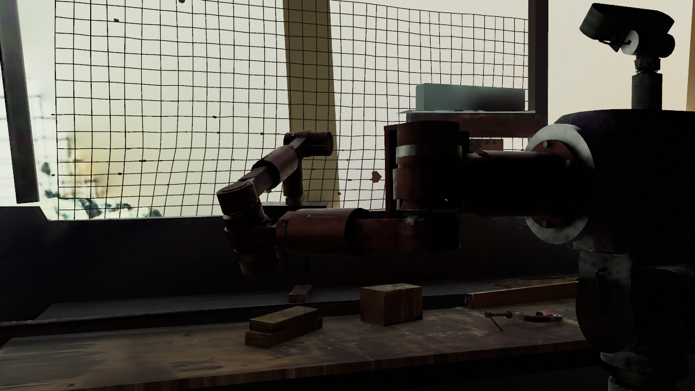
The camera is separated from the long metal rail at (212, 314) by 1.27 metres.
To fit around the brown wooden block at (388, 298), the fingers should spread 0.13 metres.
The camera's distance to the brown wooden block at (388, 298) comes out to 1.26 metres.
